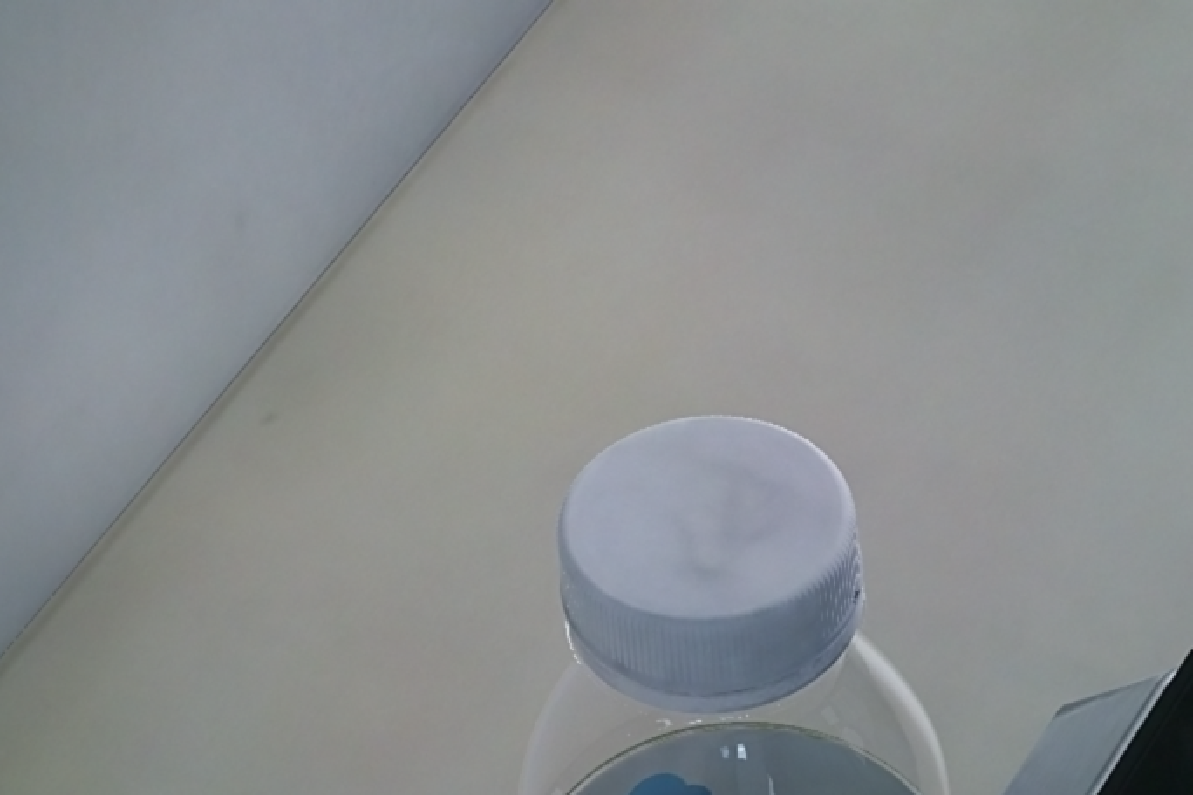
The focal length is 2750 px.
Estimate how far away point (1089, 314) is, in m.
0.71
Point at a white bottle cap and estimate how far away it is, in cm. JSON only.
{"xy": [705, 565], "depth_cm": 35.7}
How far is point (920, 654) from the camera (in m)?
0.65
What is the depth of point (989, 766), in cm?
62.2
